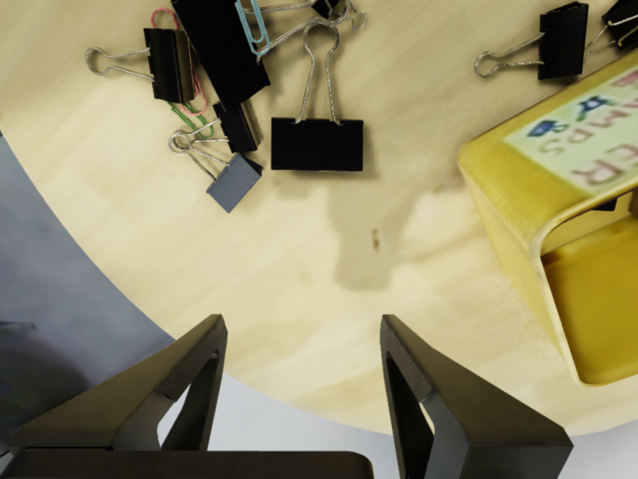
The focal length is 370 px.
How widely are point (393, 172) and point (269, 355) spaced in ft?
0.624

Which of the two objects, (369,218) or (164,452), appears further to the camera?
(369,218)

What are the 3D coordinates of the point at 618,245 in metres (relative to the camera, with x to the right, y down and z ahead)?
(0.200, 0.004, 0.253)

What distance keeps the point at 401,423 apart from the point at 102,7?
0.730 ft

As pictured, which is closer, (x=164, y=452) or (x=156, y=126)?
(x=164, y=452)

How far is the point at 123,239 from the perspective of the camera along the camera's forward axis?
0.249 m

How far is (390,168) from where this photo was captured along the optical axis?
0.768 feet

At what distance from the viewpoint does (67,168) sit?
219mm

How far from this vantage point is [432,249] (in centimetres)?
27.2

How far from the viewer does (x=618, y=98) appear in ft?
0.587

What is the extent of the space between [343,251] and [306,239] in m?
0.029

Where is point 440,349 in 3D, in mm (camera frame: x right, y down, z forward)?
(109, 99, 336)

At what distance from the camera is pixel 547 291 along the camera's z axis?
6.40 inches

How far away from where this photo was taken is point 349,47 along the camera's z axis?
195 millimetres

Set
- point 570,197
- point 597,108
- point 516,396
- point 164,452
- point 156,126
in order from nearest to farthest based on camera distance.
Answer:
1. point 164,452
2. point 570,197
3. point 597,108
4. point 156,126
5. point 516,396

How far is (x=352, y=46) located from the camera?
0.195 meters

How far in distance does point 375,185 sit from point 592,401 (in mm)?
366
